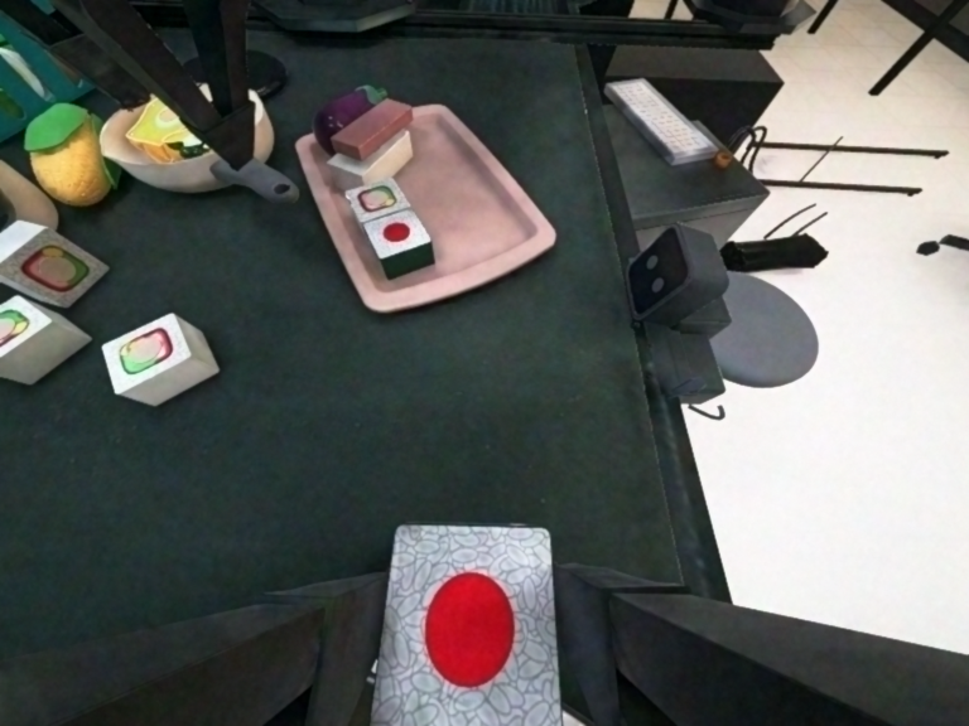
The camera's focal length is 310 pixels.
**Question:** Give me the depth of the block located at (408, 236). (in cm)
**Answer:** 20.5 cm, roughly.

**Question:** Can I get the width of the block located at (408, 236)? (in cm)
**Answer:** Around 3.7 cm, I'd say.

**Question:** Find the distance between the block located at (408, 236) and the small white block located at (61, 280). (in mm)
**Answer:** roughly 225 mm

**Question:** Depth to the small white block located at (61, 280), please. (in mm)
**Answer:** 197 mm.

